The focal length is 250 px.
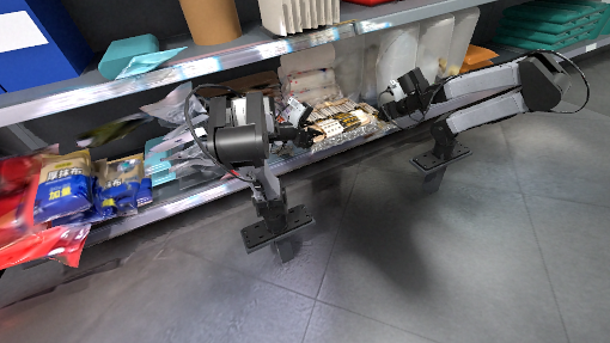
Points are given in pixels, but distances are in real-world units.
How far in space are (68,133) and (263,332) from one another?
1066 mm

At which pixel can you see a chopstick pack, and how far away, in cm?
[327, 128], 82.2 cm

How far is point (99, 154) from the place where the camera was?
3.587 feet

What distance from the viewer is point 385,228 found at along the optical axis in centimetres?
89.4

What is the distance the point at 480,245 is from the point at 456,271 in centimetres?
13.7

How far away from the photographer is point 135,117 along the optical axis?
88.6 centimetres

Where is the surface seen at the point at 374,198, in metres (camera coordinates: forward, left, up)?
(0.999, -0.278, -0.110)

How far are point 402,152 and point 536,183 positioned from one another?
504mm

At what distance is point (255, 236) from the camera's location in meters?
0.71

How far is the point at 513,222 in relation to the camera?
2.819 ft

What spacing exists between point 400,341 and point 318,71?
37.79 inches

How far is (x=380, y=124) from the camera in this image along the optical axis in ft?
3.41

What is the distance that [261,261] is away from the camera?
0.85 m

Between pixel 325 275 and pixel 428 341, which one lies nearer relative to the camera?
pixel 428 341

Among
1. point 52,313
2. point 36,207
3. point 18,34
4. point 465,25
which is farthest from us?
point 465,25

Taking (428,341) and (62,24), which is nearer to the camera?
(428,341)

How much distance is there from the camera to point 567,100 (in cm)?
136.3

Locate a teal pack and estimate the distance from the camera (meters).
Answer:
[123,50], 0.671 meters

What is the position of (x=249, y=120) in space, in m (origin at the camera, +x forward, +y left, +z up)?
(0.418, 0.093, 0.086)
